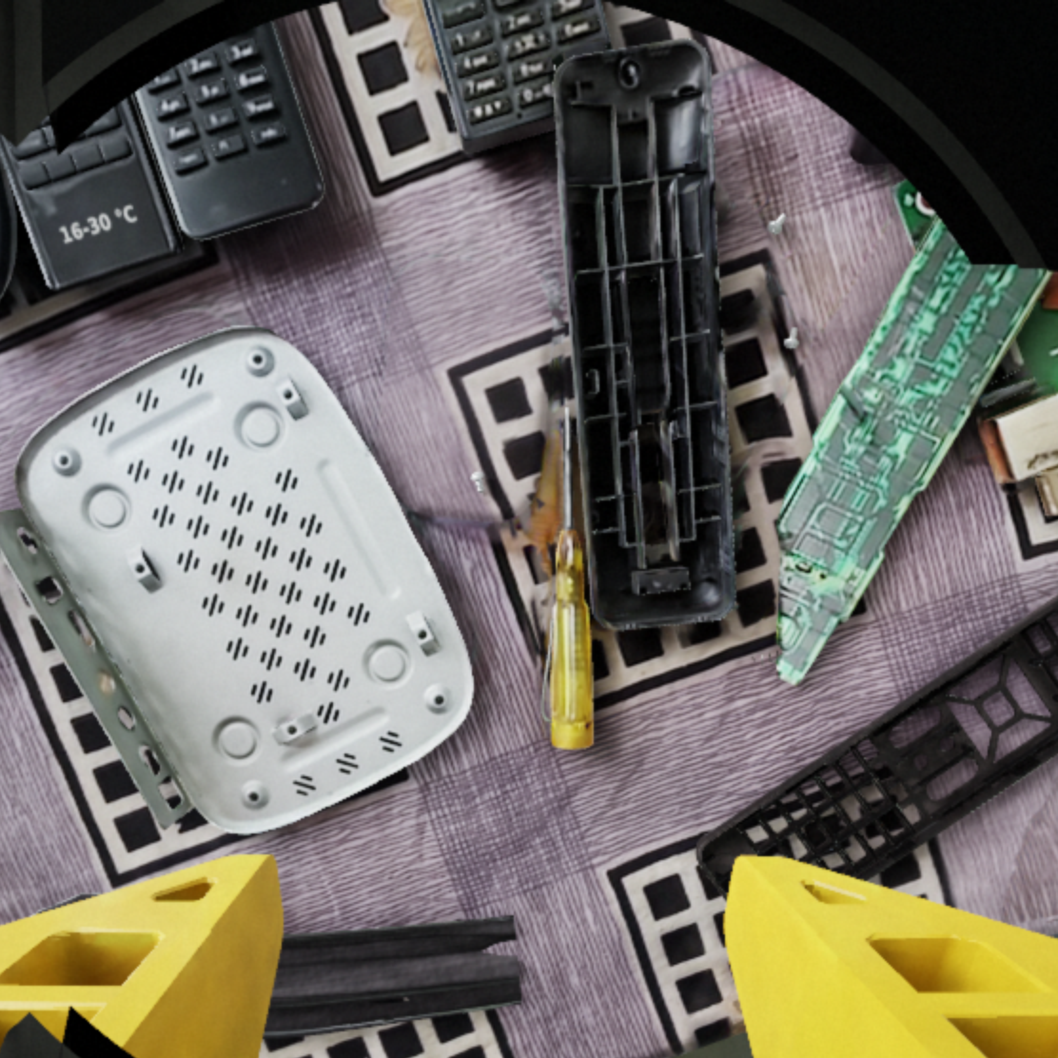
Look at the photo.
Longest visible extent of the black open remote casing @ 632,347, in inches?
I'd put the black open remote casing @ 632,347 at 7.5 inches.
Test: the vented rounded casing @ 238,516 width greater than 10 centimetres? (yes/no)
Yes
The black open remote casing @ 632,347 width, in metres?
Close to 0.052 metres.
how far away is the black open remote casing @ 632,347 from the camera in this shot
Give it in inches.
I'd say 10.8 inches.
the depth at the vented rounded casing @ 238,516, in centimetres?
Somewhere near 29.6 centimetres.
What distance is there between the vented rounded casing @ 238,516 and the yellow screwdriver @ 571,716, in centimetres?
I get 14.1 centimetres.
